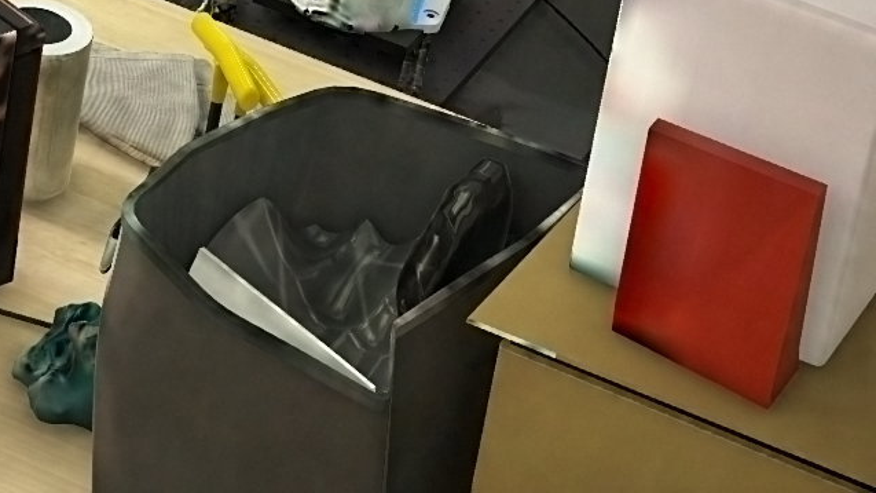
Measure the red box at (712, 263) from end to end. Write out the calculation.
True span ~ 13.2 cm
Edges: (625, 246), (809, 282)
Span in the image = sqrt((809 - 625)**2 + (282 - 246)**2) = 187 px
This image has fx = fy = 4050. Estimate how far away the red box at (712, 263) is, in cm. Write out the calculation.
Depth = focal length * true span / span in the image = 4050 * 13.2 / 187 = 285.9 cm
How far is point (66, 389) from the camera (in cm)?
328.5
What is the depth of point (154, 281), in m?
2.989
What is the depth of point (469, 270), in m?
3.089
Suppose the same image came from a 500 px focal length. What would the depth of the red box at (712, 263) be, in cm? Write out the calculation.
Depth = focal length * true span / span in the image = 500 * 13.2 / 187 = 35.3 cm
